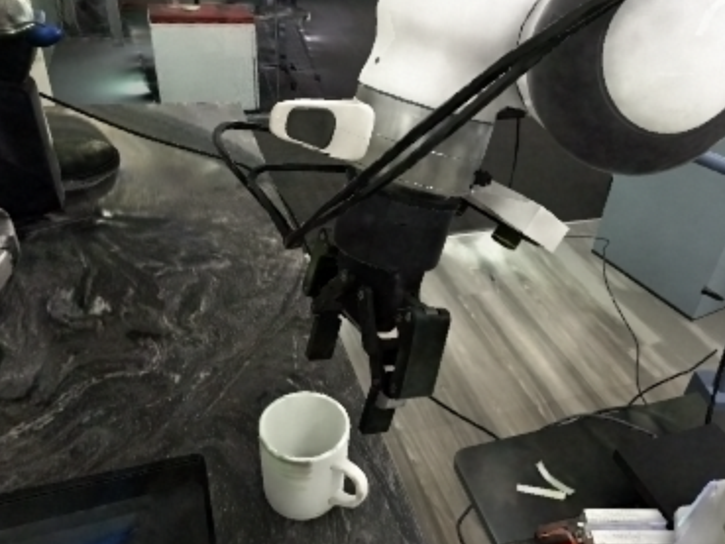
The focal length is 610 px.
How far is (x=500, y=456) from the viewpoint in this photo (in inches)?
31.10

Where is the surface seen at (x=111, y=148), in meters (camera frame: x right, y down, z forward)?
(-0.444, -0.220, 1.126)

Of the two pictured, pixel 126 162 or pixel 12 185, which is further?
pixel 126 162

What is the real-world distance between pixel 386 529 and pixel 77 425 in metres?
0.34

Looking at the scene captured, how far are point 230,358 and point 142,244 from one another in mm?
300

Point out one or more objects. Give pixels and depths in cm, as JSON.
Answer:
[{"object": "white mug", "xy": [295, 427], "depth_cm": 59.7}]

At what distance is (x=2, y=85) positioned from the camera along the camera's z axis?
2.909 ft

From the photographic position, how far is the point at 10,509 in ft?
1.96

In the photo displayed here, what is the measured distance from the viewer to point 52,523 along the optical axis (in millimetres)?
686

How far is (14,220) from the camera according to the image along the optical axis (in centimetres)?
97.0

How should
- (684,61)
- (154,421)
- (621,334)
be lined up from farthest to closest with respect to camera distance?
(621,334), (154,421), (684,61)

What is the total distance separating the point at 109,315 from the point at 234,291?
0.519ft

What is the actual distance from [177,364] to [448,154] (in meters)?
0.50

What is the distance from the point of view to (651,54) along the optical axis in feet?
0.78

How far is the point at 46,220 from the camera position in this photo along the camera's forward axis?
0.96 m

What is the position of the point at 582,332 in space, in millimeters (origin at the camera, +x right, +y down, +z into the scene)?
(811, 224, 2192)

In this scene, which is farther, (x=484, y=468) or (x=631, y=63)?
(x=484, y=468)

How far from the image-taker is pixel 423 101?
337 millimetres
